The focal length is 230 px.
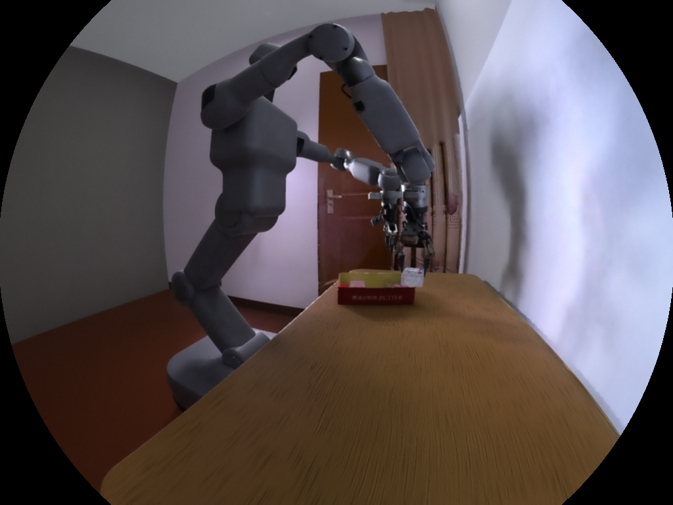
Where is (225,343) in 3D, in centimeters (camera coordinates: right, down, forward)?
(-42.8, 35.0, 77.9)

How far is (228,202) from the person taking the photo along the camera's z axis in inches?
25.62

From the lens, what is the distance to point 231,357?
0.758 meters

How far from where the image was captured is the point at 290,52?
1.183 feet

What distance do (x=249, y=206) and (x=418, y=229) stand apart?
1.541 ft

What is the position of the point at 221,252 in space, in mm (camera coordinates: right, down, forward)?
(-395, 1, 731)

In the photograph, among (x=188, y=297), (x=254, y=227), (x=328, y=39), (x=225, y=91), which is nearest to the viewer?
(x=328, y=39)

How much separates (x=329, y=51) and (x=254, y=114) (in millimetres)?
304

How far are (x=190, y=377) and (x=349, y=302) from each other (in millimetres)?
676

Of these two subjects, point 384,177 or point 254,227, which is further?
point 384,177

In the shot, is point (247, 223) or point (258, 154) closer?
point (258, 154)

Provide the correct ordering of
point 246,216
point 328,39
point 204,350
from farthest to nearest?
point 204,350 → point 246,216 → point 328,39

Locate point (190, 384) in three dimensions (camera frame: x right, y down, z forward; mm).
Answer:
(-535, 486, 642)

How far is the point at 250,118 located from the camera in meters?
0.550

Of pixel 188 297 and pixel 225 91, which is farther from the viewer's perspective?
pixel 188 297

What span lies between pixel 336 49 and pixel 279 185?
0.484 meters

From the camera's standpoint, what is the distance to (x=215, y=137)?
0.585 m

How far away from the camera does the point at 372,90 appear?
1.314 ft

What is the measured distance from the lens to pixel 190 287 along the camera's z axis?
2.566 ft

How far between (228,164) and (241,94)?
233 millimetres

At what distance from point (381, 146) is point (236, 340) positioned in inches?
32.31

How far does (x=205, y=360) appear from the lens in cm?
79.4

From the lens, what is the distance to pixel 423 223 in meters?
0.576
